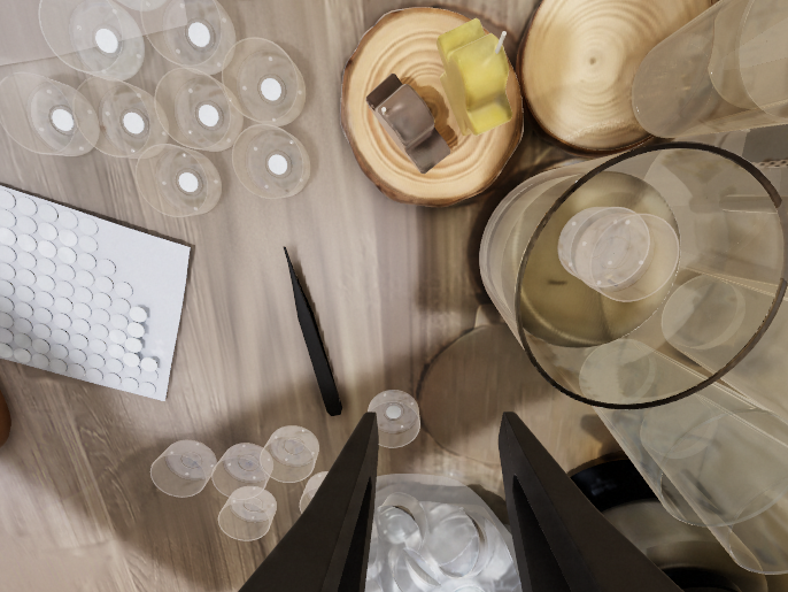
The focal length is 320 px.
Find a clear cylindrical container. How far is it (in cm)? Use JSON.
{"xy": [750, 447], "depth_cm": 16.7}
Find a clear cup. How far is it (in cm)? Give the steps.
Pixel: (254, 153)
Endpoints: (232, 161), (310, 161)
Size in pixels = 310 - 232 = 78 px
Actual size ≈ 4.0 cm
Distance from the camera = focal length × actual size / size in pixels = 320 × 4.0 / 78 = 16.4 cm
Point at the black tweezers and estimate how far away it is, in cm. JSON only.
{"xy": [330, 389], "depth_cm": 22.0}
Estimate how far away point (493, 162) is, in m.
0.179
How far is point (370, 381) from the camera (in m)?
0.224
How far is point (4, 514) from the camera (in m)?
0.245
